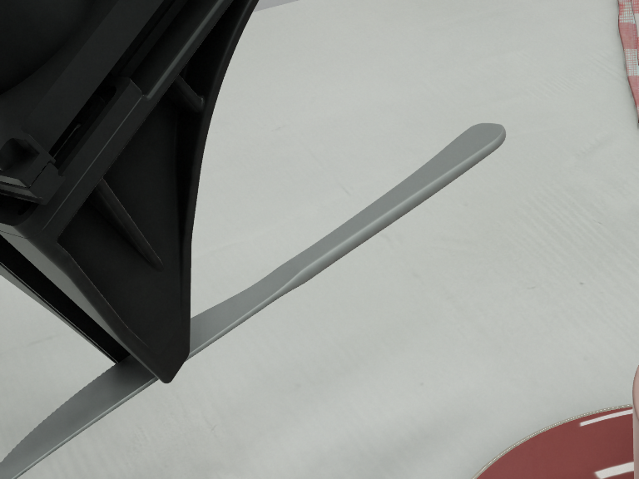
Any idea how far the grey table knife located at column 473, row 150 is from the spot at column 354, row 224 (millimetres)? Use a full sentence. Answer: distance from the grey table knife located at column 473, row 150 to the spot at column 354, row 224 is roughly 57 mm
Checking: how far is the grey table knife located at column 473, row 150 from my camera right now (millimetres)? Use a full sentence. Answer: Along the camera's viewing axis, the grey table knife located at column 473, row 150 is 488 mm out.
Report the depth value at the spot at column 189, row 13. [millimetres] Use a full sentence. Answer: From the lens, the spot at column 189, row 13 is about 382 mm away.
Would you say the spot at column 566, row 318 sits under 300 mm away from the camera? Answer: no
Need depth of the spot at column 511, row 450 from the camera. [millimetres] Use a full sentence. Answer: The estimated depth of the spot at column 511, row 450 from the camera is 551 mm.
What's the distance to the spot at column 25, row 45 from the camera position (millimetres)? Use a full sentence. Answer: The estimated depth of the spot at column 25, row 45 from the camera is 352 mm.
